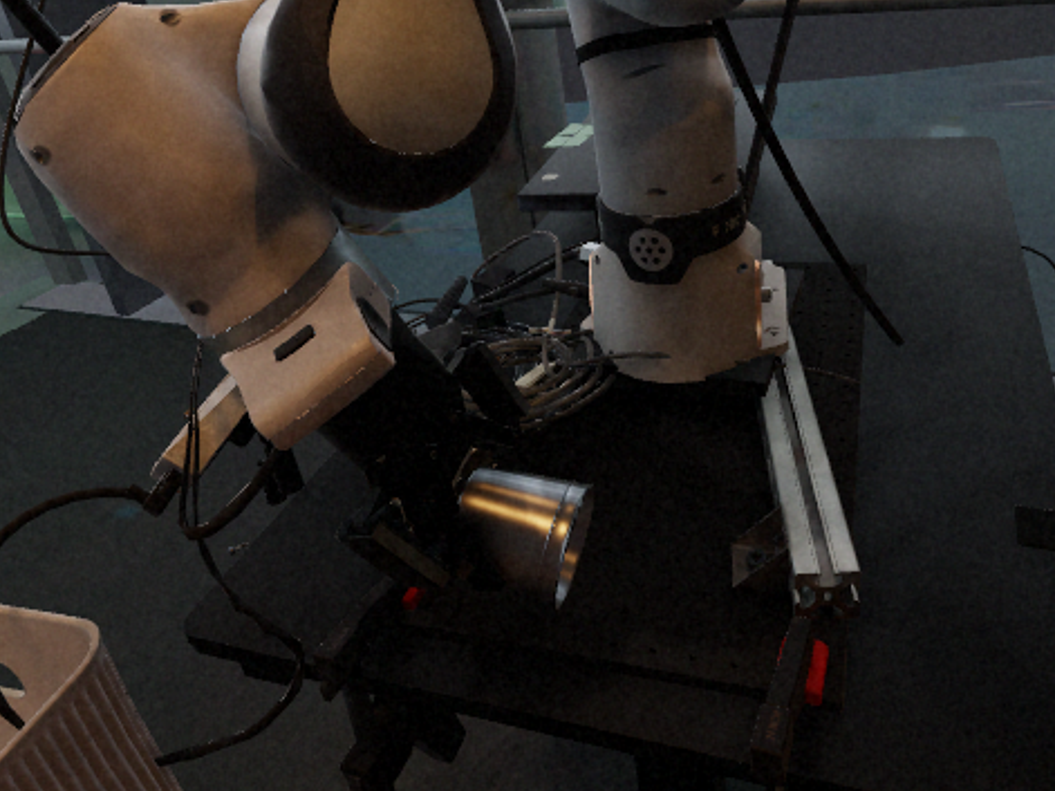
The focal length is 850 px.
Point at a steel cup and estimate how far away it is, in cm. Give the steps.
Position in the image: (545, 545)
Endpoints: (506, 583), (533, 475)
Size in the image = sqrt((533 - 506)**2 + (583 - 475)**2) = 111 px
Real size ~ 6.4 cm
Distance = focal length * real size / size in the image = 850 * 6.4 / 111 = 49.0 cm
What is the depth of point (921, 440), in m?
0.686
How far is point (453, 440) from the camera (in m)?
0.490
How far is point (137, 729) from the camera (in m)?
0.402
